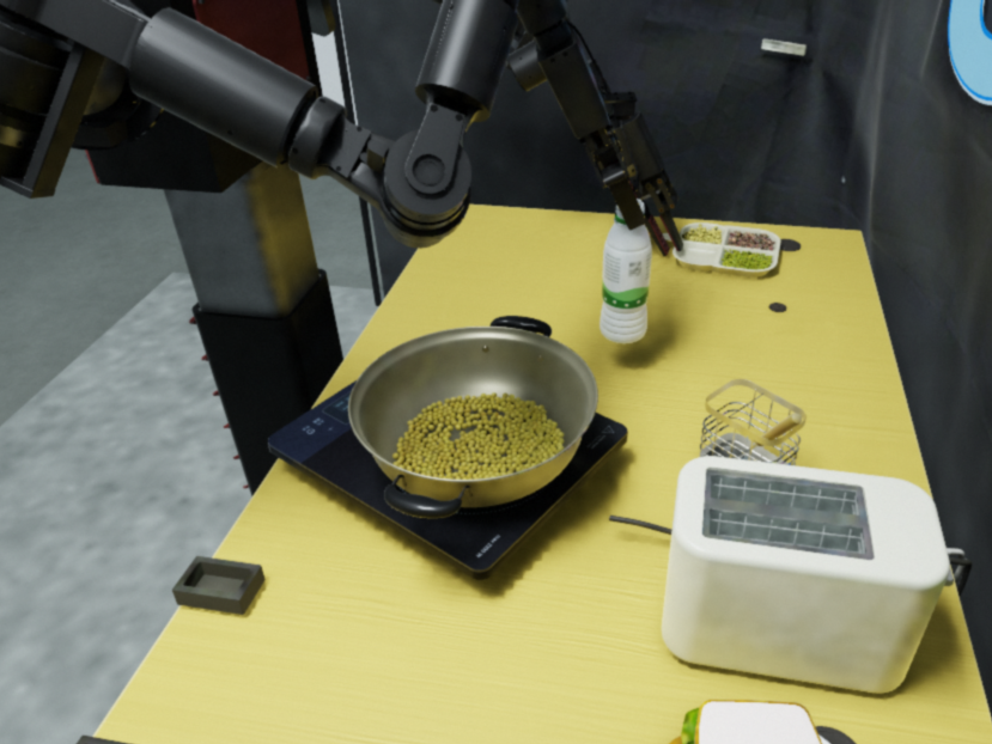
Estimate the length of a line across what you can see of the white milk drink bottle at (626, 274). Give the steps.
Actual span: about 5.9 cm
Endpoints: (603, 273), (649, 275)
Apparent span = sqrt((649 - 603)^2 + (275 - 273)^2) = 46 px
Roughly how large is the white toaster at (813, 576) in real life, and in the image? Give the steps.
Actual span: about 21.2 cm
Endpoints: (669, 559), (941, 592)
Apparent span = sqrt((941 - 669)^2 + (592 - 559)^2) = 274 px
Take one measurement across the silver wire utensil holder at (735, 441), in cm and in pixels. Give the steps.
Actual span: about 11.2 cm
Endpoints: (707, 416), (802, 425)
Apparent span = sqrt((802 - 707)^2 + (425 - 416)^2) = 95 px
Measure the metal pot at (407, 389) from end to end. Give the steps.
Actual span: about 26.2 cm
Endpoints: (361, 443), (596, 387)
Apparent span = sqrt((596 - 361)^2 + (443 - 387)^2) = 242 px
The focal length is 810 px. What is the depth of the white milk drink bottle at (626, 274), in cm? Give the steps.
Depth = focal length * actual span / apparent span = 810 * 5.9 / 46 = 103.9 cm
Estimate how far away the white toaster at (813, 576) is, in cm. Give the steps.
Depth = focal length * actual span / apparent span = 810 * 21.2 / 274 = 62.7 cm
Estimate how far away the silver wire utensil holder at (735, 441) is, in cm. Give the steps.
Depth = focal length * actual span / apparent span = 810 * 11.2 / 95 = 95.5 cm
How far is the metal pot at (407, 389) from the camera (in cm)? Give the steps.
Depth = focal length * actual span / apparent span = 810 * 26.2 / 242 = 87.7 cm
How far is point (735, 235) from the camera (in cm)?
141.9
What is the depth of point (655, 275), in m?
1.341
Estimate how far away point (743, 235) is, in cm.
142.3
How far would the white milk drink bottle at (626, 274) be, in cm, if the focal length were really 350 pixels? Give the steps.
Depth = focal length * actual span / apparent span = 350 * 5.9 / 46 = 44.9 cm
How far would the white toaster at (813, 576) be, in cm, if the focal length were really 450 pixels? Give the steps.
Depth = focal length * actual span / apparent span = 450 * 21.2 / 274 = 34.8 cm
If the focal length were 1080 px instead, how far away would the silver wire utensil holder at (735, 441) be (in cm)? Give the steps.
Depth = focal length * actual span / apparent span = 1080 * 11.2 / 95 = 127.3 cm
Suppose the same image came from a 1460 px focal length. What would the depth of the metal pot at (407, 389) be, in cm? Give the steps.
Depth = focal length * actual span / apparent span = 1460 * 26.2 / 242 = 158.1 cm
